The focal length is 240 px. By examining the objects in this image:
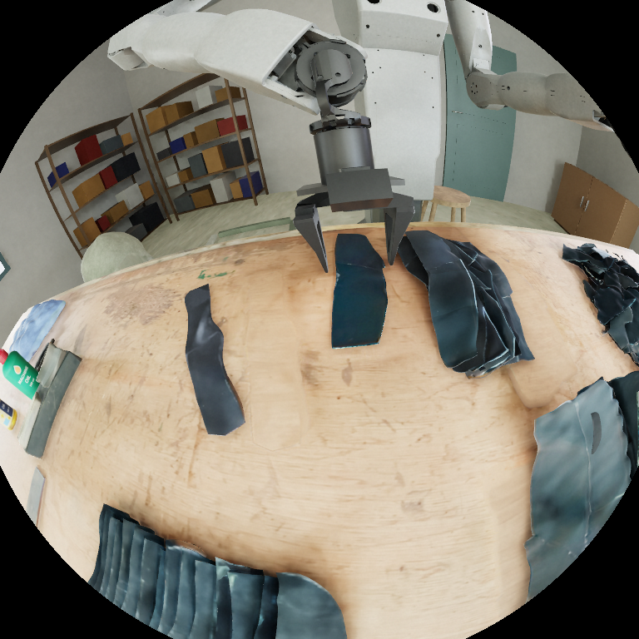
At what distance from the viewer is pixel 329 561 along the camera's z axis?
9.6 centimetres

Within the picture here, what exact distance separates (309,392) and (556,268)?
412mm

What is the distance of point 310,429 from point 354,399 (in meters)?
0.04

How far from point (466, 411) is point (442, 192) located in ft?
4.90

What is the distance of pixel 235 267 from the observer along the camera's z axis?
32.0cm

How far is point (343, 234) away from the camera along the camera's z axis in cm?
33.8

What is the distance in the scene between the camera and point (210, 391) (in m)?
0.19

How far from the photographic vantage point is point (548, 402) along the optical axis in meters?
0.14

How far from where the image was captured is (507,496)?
100 millimetres

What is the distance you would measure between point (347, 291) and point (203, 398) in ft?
0.58

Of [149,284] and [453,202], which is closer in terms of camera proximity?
[149,284]

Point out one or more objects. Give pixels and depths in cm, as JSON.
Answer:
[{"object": "narrow black strip", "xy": [200, 335], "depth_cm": 23.6}, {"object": "blue cloth", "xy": [49, 308], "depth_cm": 33.1}]

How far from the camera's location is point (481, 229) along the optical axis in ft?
1.08

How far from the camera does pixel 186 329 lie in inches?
9.81

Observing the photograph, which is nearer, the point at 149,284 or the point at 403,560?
the point at 403,560

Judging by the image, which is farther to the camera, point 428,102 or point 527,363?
point 428,102

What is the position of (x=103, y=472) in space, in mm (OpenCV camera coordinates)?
(-210, 148, 133)

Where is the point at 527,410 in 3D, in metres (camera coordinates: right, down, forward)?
(0.171, 0.075, 0.138)
